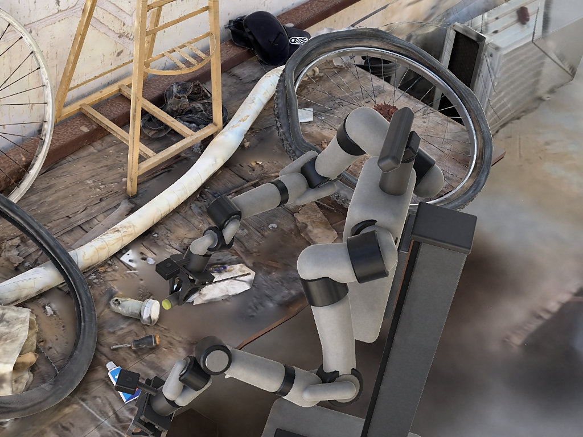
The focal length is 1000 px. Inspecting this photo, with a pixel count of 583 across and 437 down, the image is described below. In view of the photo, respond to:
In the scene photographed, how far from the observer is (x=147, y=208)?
8.621ft

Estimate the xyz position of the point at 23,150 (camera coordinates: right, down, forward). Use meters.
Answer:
(-0.739, -0.187, 2.744)

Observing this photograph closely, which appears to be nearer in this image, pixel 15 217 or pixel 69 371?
pixel 69 371

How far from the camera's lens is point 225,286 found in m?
2.54

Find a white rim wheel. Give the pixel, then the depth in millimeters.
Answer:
[49,86], 2641 millimeters

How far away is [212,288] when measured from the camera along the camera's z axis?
253.0cm

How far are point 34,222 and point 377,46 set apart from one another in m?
1.22

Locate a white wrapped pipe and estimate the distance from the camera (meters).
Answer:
(234, 137), 2.847 meters

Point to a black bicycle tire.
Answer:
(337, 36)

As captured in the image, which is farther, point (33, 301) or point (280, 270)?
point (280, 270)

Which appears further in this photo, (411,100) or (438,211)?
(411,100)

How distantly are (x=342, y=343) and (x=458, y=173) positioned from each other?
3.574ft

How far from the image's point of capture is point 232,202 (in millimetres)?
2270

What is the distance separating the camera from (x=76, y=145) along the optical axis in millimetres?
2830

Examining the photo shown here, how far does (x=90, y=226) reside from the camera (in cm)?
265.2

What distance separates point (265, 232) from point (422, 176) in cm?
67.4

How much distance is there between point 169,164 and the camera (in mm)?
2867

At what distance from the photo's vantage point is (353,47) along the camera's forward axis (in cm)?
310.0

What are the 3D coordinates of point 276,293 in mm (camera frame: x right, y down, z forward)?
(-39, 192, 2551)

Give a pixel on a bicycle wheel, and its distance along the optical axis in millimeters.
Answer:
[475,162], 2935 millimeters

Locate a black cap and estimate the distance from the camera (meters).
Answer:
(245, 32), 3.261 meters

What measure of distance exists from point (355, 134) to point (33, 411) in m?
0.91
